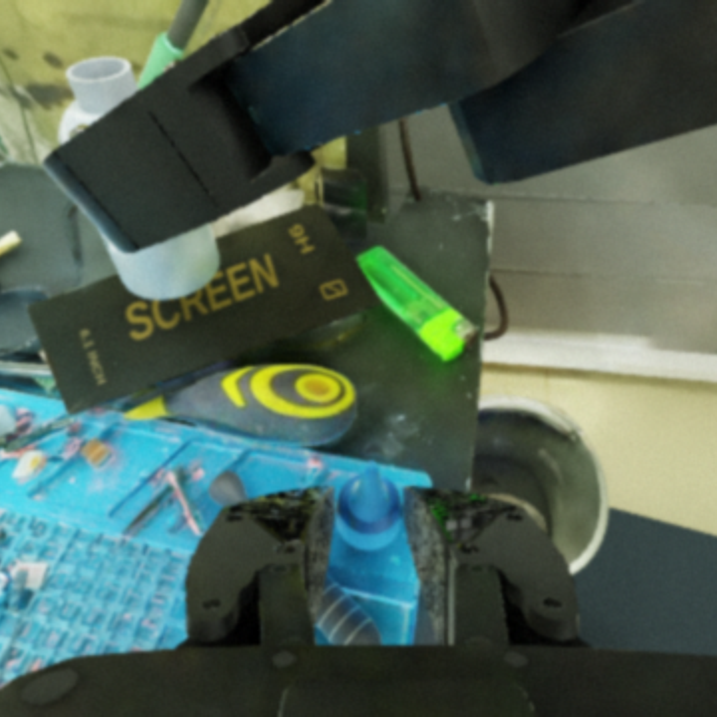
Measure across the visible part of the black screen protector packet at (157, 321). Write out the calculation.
True span ≈ 14.6 cm
Opposite edges: (48, 361), (350, 252)
Apparent span = √((350 - 48)² + (361 - 252)²) = 321 px
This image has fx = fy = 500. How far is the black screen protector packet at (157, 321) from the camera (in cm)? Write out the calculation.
Depth = focal length × true span / apparent span = 500 × 14.6 / 321 = 22.7 cm
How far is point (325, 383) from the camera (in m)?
0.202
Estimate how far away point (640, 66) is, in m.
0.065
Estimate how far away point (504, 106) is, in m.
0.075
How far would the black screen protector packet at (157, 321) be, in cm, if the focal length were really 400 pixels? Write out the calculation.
Depth = focal length × true span / apparent span = 400 × 14.6 / 321 = 18.2 cm
